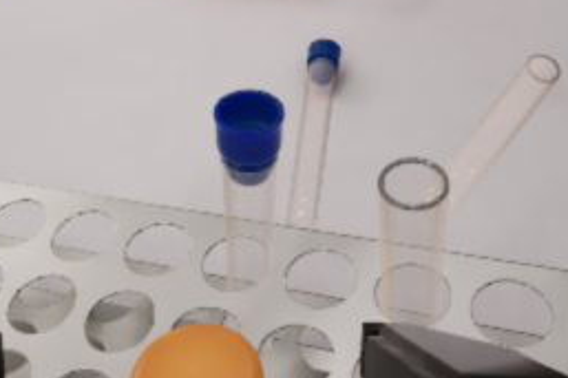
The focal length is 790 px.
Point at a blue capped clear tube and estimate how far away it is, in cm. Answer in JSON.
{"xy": [253, 202], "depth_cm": 18.9}
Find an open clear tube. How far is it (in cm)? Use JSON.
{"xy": [498, 118], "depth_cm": 32.0}
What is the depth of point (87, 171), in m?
0.354
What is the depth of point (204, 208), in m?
0.328
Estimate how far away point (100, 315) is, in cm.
27.6
